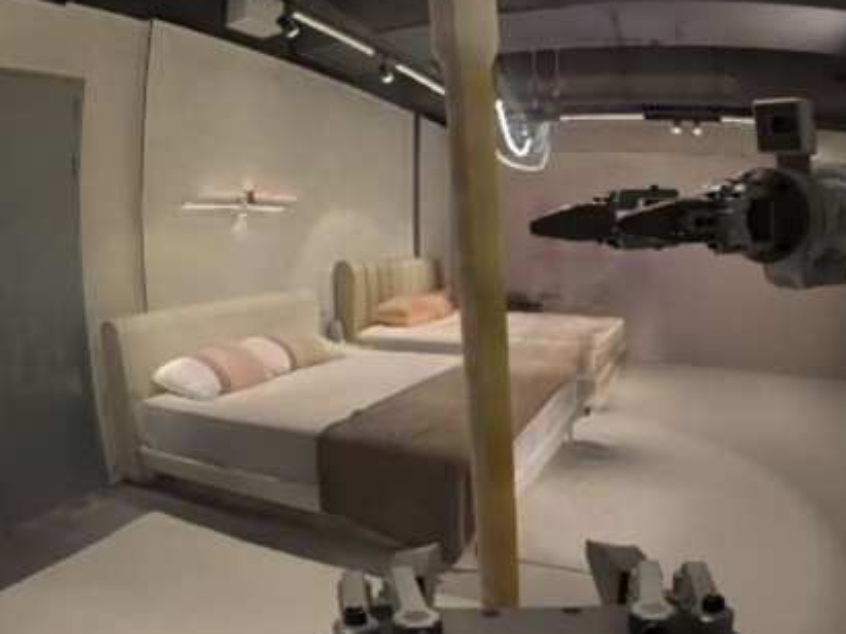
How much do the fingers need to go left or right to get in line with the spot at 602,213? right: 5.5 centimeters
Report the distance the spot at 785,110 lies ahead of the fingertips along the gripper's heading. 12.1 centimeters
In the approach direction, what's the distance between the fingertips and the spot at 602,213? 8.8 centimeters
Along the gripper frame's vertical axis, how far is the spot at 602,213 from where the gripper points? up: 16.3 centimeters
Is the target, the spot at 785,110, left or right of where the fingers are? right
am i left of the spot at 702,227 yes
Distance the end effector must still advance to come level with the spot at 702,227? 3.0 centimeters
